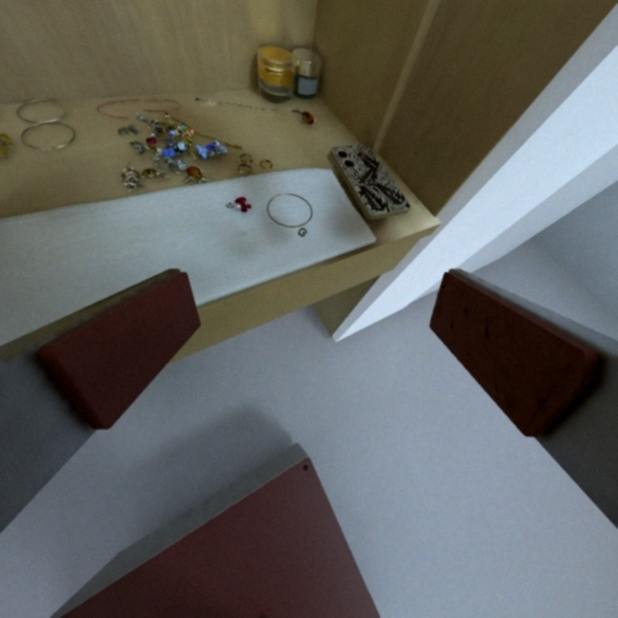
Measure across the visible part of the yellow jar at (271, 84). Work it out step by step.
Physical span ≈ 6.2 cm
Opposite edges: (258, 83), (292, 87)
Apparent span = √((292 - 258)² + (87 - 83)²) = 34 px
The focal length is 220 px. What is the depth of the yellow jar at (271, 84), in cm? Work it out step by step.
Distance = focal length · physical span / apparent span = 220 · 6.2 / 34 = 40.1 cm
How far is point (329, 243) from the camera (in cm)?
28.9
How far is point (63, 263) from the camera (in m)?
0.226
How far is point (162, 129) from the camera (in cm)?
32.6
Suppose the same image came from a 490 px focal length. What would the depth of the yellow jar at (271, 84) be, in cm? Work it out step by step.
Distance = focal length · physical span / apparent span = 490 · 6.2 / 34 = 89.4 cm
